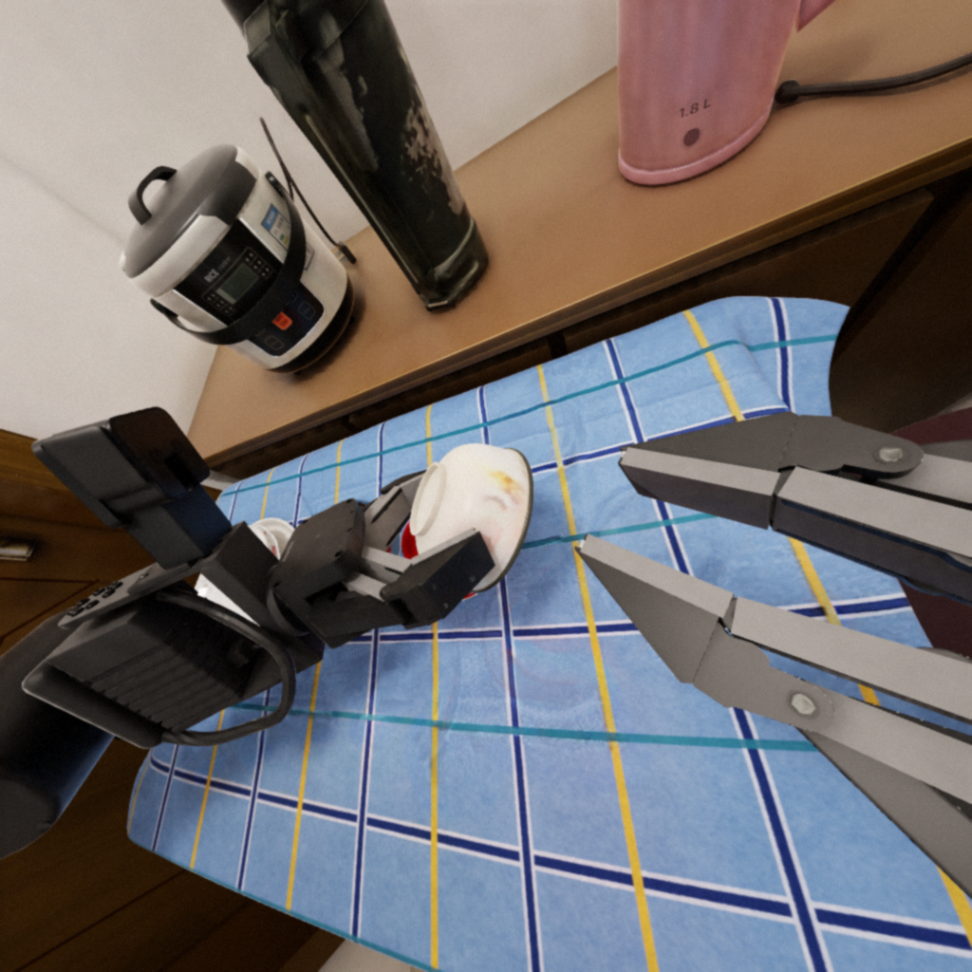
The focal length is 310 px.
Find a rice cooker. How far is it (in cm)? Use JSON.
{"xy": [253, 246], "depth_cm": 36.0}
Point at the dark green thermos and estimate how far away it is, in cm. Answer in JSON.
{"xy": [369, 101], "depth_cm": 25.6}
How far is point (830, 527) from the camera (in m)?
0.07
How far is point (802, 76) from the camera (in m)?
0.31
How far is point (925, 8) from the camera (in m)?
0.28
